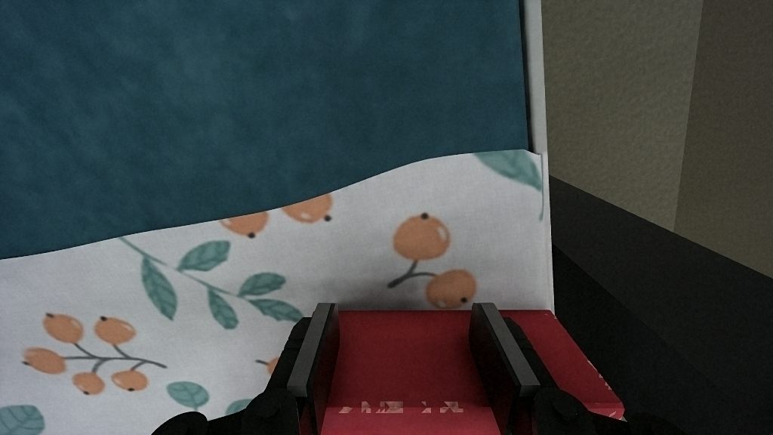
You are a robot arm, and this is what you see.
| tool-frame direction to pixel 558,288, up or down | Down |
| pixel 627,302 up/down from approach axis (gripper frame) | Down: 10.2 cm |
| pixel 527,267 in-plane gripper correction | Right: 5.6 cm and up: 1.1 cm |
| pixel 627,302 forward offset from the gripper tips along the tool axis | 15.0 cm |
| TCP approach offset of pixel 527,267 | 2.5 cm |
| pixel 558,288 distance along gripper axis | 26.3 cm |
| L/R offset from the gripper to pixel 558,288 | Right: 24.1 cm |
